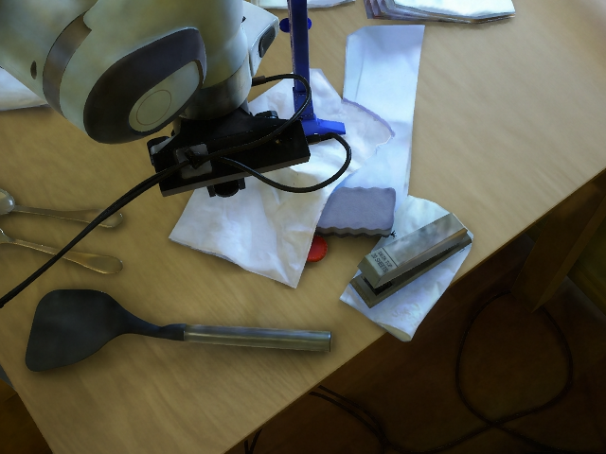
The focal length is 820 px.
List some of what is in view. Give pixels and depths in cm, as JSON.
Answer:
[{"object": "white strip", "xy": [384, 55], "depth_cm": 106.7}, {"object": "purple-grey sponge", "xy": [352, 210], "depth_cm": 94.6}, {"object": "white napkin", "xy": [401, 315], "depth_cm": 90.4}, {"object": "grey stapler", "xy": [413, 256], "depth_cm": 88.0}, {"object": "spatula", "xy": [67, 328], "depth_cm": 89.1}]

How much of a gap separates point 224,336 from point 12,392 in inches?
36.92

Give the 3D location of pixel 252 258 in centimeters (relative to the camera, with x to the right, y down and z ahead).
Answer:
(-5.8, 3.7, 94.4)

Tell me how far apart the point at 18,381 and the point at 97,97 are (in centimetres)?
43.5

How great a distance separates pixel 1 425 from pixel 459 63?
114.1cm

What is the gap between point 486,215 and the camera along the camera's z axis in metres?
0.961

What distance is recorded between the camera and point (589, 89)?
1035 mm

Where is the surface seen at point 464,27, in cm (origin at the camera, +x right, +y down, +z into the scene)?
(21.4, -26.4, 108.5)

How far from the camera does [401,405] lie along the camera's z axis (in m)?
1.608

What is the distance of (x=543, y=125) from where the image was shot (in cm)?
101.4

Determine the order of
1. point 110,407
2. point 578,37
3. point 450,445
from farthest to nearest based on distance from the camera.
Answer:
1. point 450,445
2. point 578,37
3. point 110,407

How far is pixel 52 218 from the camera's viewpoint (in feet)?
3.206

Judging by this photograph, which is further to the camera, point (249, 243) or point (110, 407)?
point (249, 243)

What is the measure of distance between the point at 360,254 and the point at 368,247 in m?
0.014

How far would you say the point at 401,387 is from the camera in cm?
162.4

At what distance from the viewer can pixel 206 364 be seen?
89.1 centimetres

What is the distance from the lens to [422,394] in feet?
5.301

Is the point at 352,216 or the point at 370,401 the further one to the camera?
the point at 370,401
